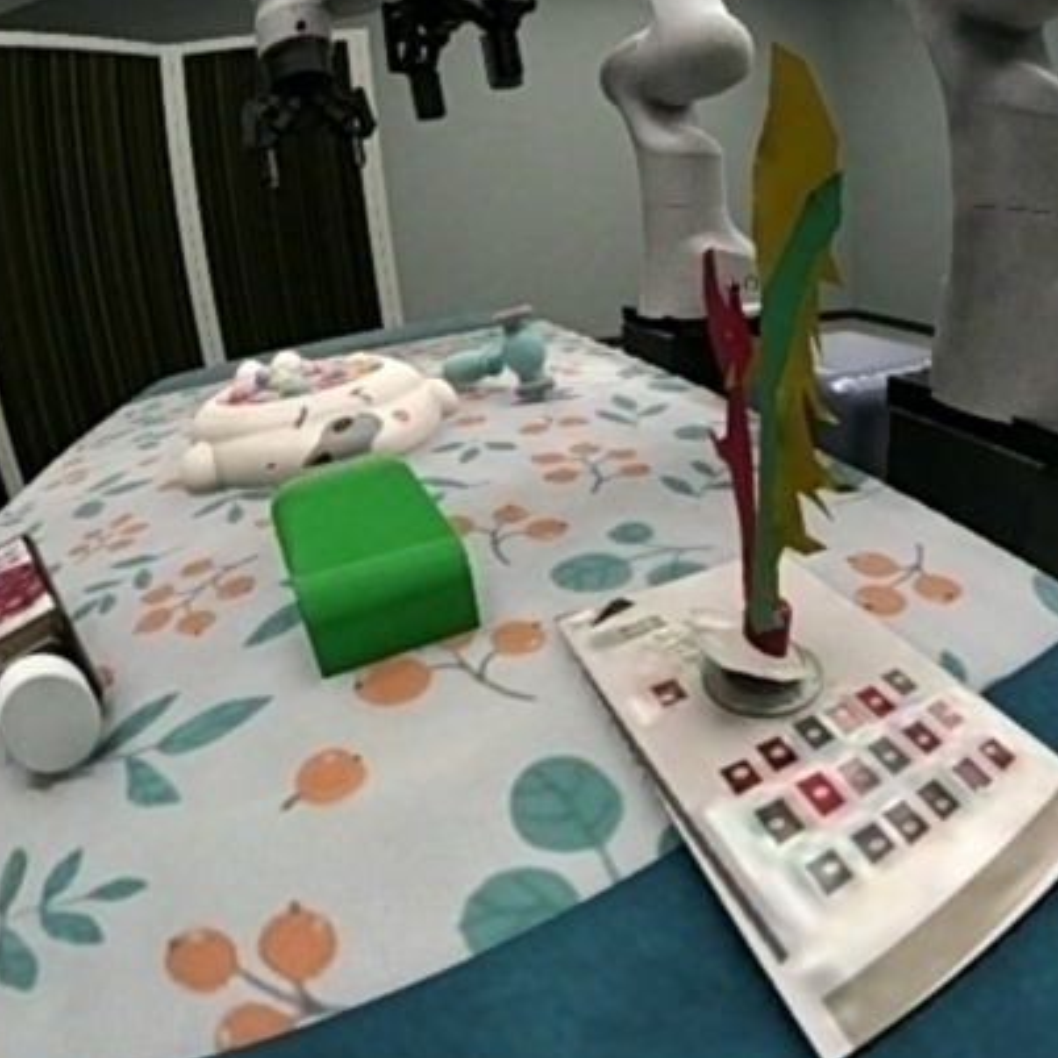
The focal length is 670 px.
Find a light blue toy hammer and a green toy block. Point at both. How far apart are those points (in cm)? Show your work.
Light blue toy hammer: at (472, 367), depth: about 59.3 cm
Green toy block: at (361, 580), depth: about 23.4 cm
Gap in the image plane: about 15.2 cm
Depth gap = 59.3 - 23.4 = 35.9 cm
Straight-line distance = sqrt(gap in the image plane^2 + depth gap^2) = sqrt(15.2^2 + 35.9^2) = 39.0 cm
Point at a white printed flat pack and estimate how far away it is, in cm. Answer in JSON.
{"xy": [804, 811], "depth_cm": 15.4}
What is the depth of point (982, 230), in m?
0.351
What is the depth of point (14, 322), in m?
0.911
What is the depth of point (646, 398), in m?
0.534
